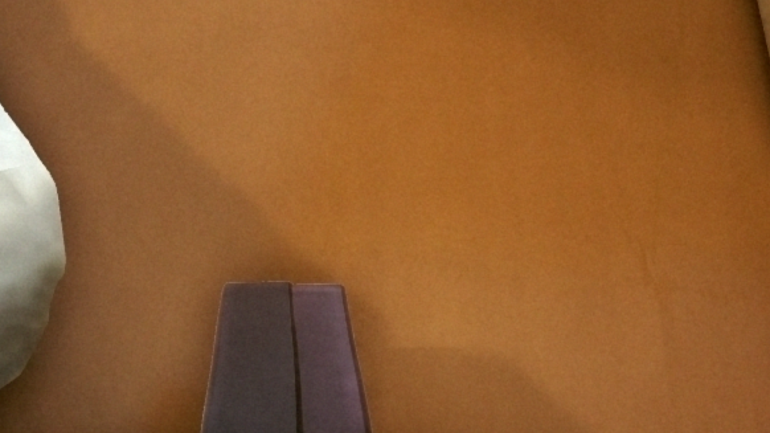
What direction, left or right, puts the gripper in line with the surface at x=766, y=382?
Right.
how do i move the hand so it points straight at the surface at x=343, y=190, left/right and up/down
A rough figure will do.
Right by 0.01m, up by 0.01m.
Looking through the gripper camera, what's the vertical distance between the gripper's aim line and the surface at x=766, y=382? A rough figure will do.
Down by 0.02m.
